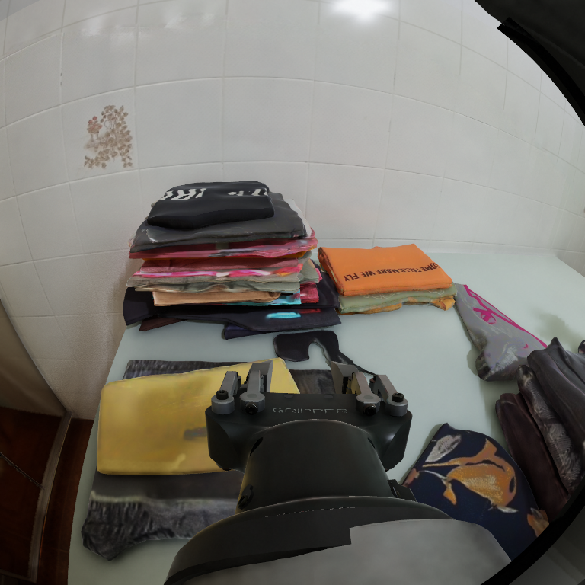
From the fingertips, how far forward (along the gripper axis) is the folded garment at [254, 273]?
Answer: Approx. 19.7 cm
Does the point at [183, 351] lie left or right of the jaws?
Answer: Left
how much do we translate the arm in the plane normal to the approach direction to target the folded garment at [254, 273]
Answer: 6.5 cm left, 7.3 cm up
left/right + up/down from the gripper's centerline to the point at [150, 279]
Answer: 22.3 cm left, 6.6 cm up
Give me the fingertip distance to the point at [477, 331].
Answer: Approx. 40.6 cm
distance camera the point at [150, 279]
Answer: Approx. 39.6 cm
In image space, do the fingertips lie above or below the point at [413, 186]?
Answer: Below
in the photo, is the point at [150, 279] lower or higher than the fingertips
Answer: Higher
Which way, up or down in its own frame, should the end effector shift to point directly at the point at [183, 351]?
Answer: Down
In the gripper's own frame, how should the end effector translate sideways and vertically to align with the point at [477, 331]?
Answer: 33.9 cm right, 3.0 cm down
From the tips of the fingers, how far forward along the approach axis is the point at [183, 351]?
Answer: Approx. 18.3 cm
